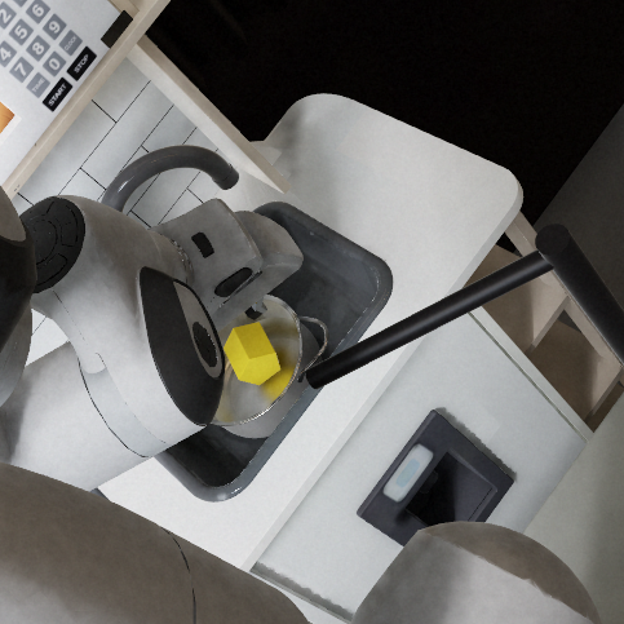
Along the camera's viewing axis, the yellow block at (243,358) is 1.044 metres out.
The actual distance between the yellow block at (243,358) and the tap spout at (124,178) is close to 0.189 metres.
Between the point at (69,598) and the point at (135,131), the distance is 0.695 metres.
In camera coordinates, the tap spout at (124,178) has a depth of 0.974 metres.
